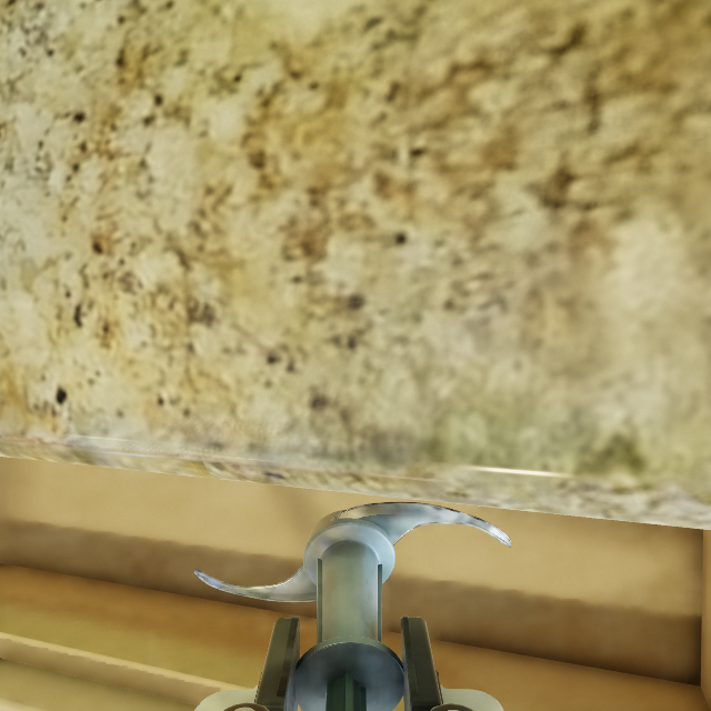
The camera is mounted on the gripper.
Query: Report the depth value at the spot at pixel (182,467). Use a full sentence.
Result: From the look of it, the spot at pixel (182,467) is 17.4 cm from the camera.
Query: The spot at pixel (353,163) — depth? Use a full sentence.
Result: The spot at pixel (353,163) lies at roughly 15.4 cm from the camera.
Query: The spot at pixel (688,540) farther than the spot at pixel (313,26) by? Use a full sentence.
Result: The spot at pixel (688,540) is more remote from the camera than the spot at pixel (313,26) by 9.2 cm.
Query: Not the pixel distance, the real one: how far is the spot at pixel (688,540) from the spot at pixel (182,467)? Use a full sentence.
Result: The actual distance between the spot at pixel (688,540) and the spot at pixel (182,467) is close to 20.4 cm.
